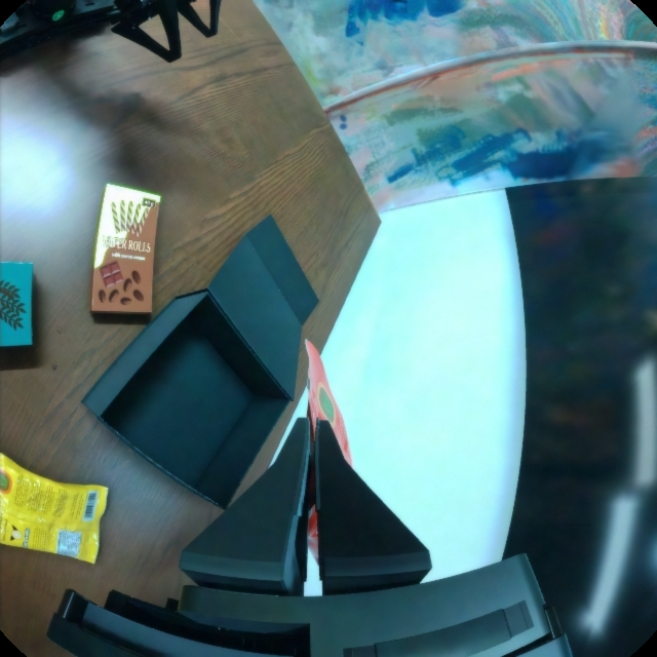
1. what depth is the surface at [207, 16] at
approx. 350 mm
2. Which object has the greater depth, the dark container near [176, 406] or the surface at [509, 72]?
the surface at [509, 72]
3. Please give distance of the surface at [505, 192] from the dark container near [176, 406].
approx. 1070 mm
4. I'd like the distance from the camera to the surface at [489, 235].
approx. 730 mm
